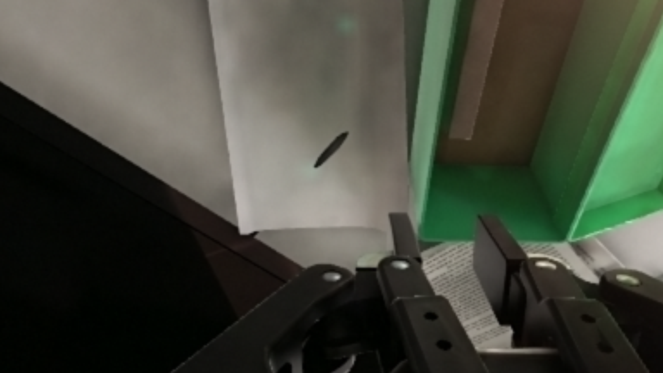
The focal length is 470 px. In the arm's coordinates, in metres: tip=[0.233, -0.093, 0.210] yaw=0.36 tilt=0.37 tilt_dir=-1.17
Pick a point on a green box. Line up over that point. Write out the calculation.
Green box: at (606, 0)
Going straight down, the gripper lands at: (413, 89)
Gap right in the image ≈ 0.077 m
Gap up in the image ≈ 0.057 m
Image right, in the arm's axes = (cos(yaw), sin(yaw)) = (cos(0.36), sin(0.36)) = (0.936, 0.352)
Image up, in the arm's axes = (-sin(yaw), cos(yaw)) = (-0.352, 0.936)
Move = gap right * image right + gap up * image up = 0.077 * (0.936, 0.352) + 0.057 * (-0.352, 0.936) = (0.052, 0.080) m
Target = tip + move = (0.233, -0.093) + (0.052, 0.080) = (0.285, -0.013) m
Length of the move = sqrt(0.052^2 + 0.080^2) = 0.095 m
Already lined up (within 0.02 m)? 0.095 >= 0.02, so no
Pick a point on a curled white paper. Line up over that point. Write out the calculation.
Curled white paper: at (285, 94)
Going straight down, the gripper lands at: (413, 89)
Gap right in the image ≈ -0.066 m
Gap up in the image ≈ 0.006 m
Image right, in the arm's axes = (cos(yaw), sin(yaw)) = (cos(0.36), sin(0.36)) = (0.936, 0.352)
Image up, in the arm's axes = (-sin(yaw), cos(yaw)) = (-0.352, 0.936)
Move = gap right * image right + gap up * image up = -0.066 * (0.936, 0.352) + 0.006 * (-0.352, 0.936) = (-0.064, -0.018) m
Target = tip + move = (0.233, -0.093) + (-0.064, -0.018) = (0.169, -0.111) m
Length of the move = sqrt((-0.064)^2 + (-0.018)^2) = 0.066 m
Already lined up (within 0.02 m)? 0.066 >= 0.02, so no
